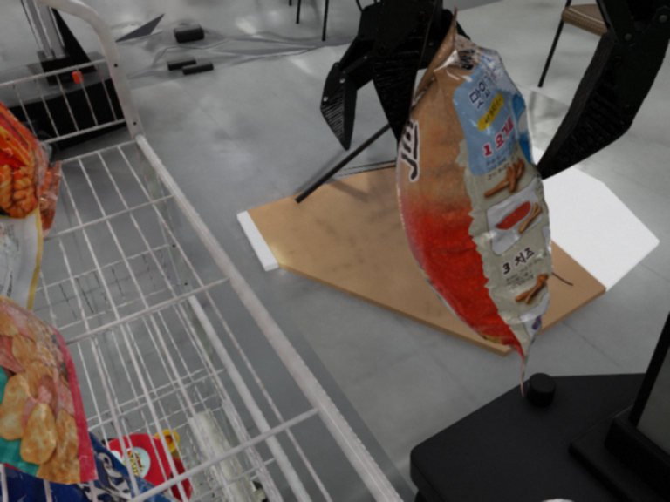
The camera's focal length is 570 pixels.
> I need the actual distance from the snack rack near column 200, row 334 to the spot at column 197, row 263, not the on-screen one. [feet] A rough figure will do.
4 ft
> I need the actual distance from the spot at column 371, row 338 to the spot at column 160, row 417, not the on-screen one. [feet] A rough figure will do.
2 ft
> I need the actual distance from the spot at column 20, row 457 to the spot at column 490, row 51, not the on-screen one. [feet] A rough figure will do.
1 ft
